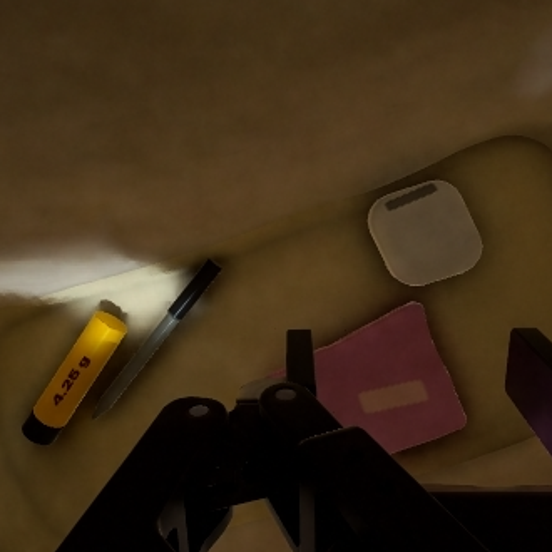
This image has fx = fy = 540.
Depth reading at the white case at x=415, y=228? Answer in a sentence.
That's 0.217 m.
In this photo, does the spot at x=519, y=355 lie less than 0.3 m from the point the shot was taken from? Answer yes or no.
yes
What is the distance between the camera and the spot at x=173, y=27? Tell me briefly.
Close to 0.107 m.
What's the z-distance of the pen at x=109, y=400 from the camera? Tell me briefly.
0.245 m, roughly.
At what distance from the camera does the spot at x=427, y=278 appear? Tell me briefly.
Maybe 0.219 m.
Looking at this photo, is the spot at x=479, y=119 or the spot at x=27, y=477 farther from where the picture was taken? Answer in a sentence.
The spot at x=27, y=477 lies farther out.
